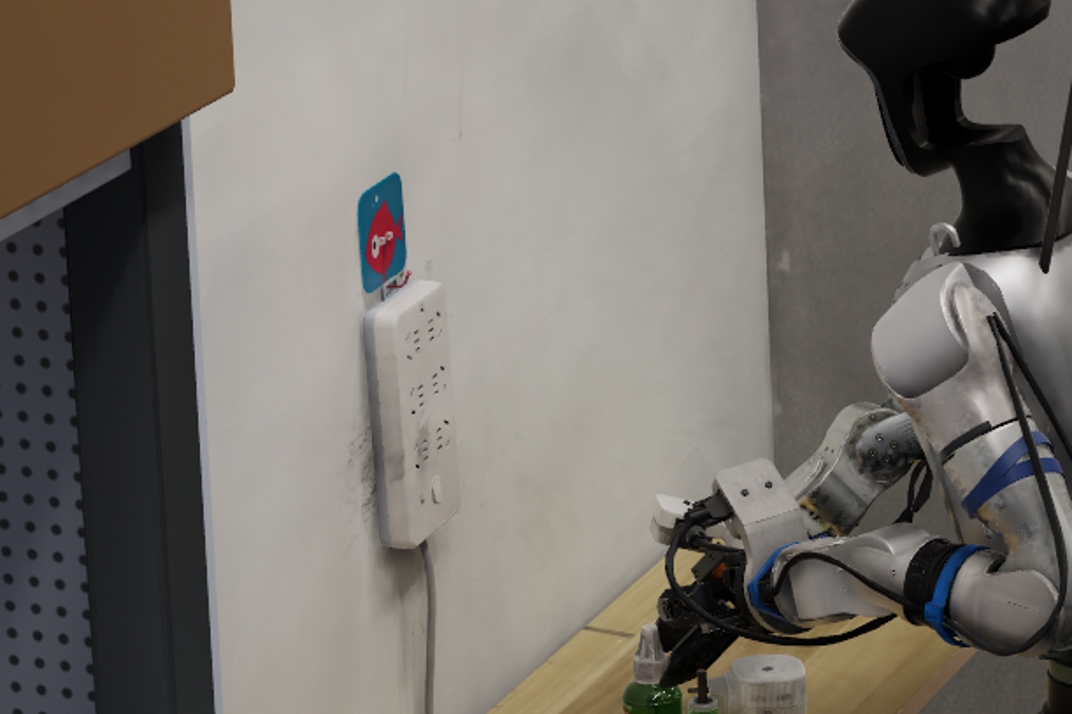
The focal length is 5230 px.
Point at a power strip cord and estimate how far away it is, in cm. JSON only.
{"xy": [428, 678], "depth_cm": 382.1}
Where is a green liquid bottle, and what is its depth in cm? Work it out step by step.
Location: (639, 702)
Edges: (623, 707), (682, 707)
Span in pixels = 682 − 623 = 59 px
Physical span ≈ 4.4 cm
Distance = focal length × physical span ÷ span in pixels = 5230 × 4.4 ÷ 59 = 390.0 cm
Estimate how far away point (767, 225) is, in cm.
443.0
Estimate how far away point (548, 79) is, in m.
3.98
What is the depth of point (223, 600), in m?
3.52
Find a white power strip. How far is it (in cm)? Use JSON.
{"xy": [406, 469], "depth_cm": 372.0}
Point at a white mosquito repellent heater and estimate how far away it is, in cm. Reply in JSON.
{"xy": [769, 678], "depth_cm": 385.0}
